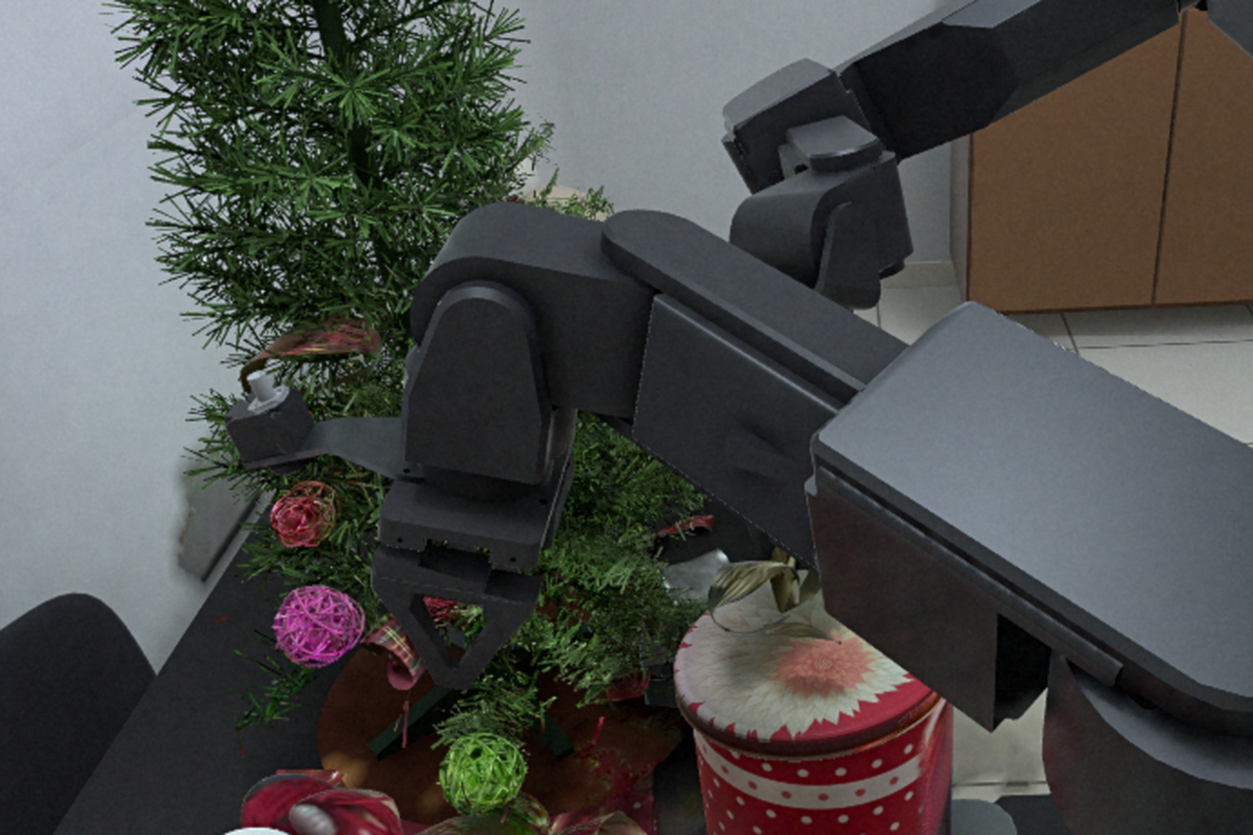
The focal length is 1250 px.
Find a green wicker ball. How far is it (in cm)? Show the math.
Pixel: (467, 772)
Edges: (454, 805), (508, 741)
Size in pixels = sqrt((508 - 454)^2 + (805 - 741)^2) = 84 px
Physical size ≈ 4.8 cm
Depth = focal length * physical size / size in pixels = 1250 * 4.8 / 84 = 71.4 cm
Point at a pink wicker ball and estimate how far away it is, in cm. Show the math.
Pixel: (309, 616)
Edges: (303, 664), (333, 588)
Size in pixels = sqrt((333 - 303)^2 + (664 - 588)^2) = 82 px
Physical size ≈ 4.6 cm
Depth = focal length * physical size / size in pixels = 1250 * 4.6 / 82 = 70.1 cm
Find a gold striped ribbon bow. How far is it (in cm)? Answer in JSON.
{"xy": [738, 578], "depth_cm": 68.2}
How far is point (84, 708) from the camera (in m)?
0.952
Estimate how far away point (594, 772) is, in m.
0.872
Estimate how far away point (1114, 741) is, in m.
0.333
